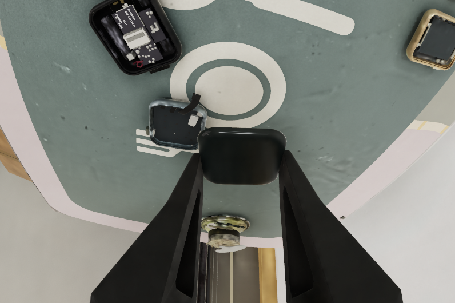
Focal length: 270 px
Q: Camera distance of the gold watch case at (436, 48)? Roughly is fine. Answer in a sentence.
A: That's 13 centimetres.
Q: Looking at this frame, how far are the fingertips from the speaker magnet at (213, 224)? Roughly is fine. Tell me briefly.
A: approx 22 centimetres
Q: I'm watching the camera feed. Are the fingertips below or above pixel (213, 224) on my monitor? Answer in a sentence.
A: In the photo, the fingertips are above pixel (213, 224).
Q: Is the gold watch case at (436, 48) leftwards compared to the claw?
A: no
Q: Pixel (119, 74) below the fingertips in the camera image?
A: No.
